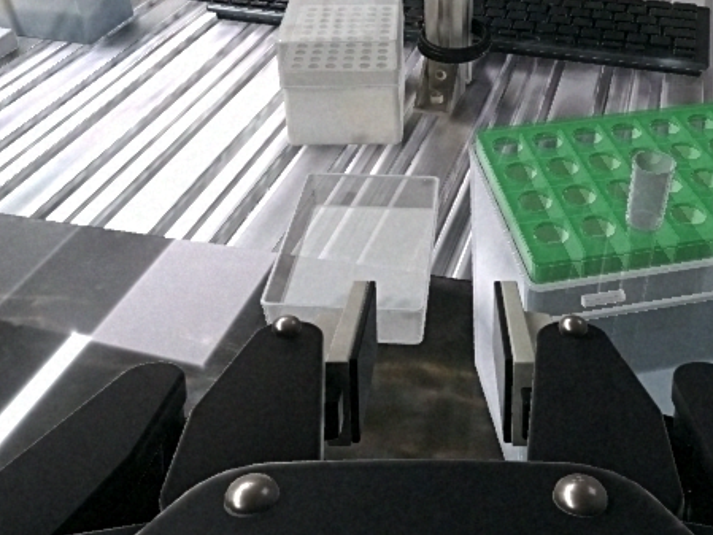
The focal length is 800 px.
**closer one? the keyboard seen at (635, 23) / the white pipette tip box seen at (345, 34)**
white pipette tip box

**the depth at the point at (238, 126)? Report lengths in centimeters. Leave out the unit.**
59.1

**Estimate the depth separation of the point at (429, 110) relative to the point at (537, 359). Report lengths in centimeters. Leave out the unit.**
45.9

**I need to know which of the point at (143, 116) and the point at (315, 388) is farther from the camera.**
point at (143, 116)

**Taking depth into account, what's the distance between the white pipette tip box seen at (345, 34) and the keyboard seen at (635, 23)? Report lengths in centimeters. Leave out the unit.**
28.4

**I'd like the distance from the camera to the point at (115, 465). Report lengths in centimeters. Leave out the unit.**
11.0

